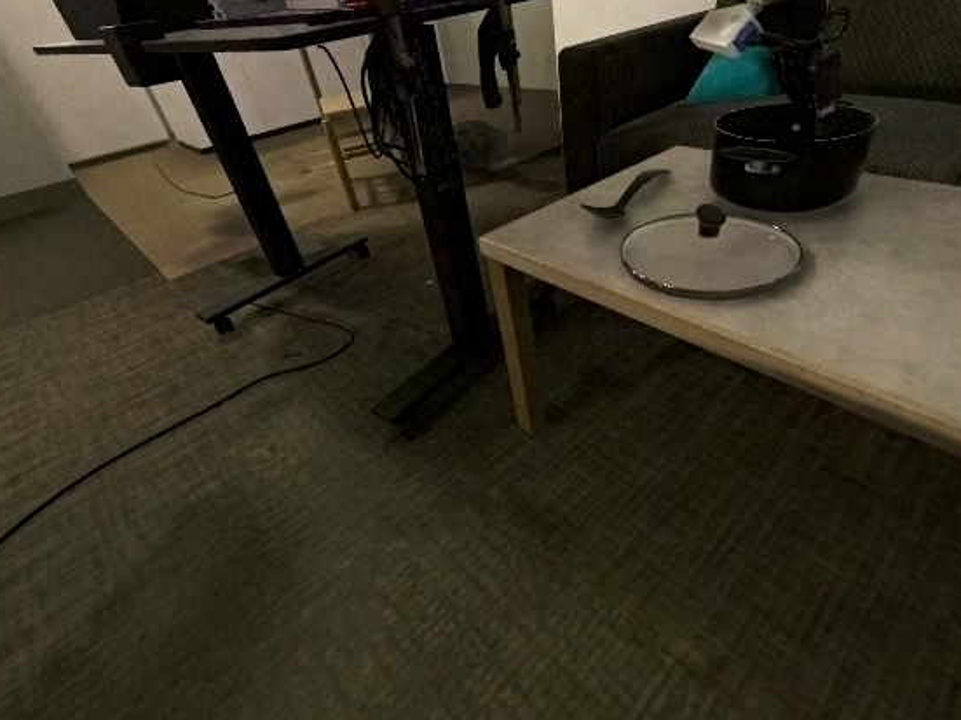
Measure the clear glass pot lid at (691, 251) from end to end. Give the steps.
Actual size ≈ 23.2 cm
Edge pixels: (619, 251), (803, 251)
Size in the image = 803 − 619 = 184 px
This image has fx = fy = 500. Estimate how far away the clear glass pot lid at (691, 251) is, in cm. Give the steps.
Distance = focal length × actual size / size in the image = 500 × 23.2 / 184 = 63.0 cm
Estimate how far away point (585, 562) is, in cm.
82.4
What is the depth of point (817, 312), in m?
0.557
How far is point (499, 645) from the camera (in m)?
0.736
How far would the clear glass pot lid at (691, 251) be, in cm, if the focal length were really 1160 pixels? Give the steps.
Distance = focal length × actual size / size in the image = 1160 × 23.2 / 184 = 146.3 cm
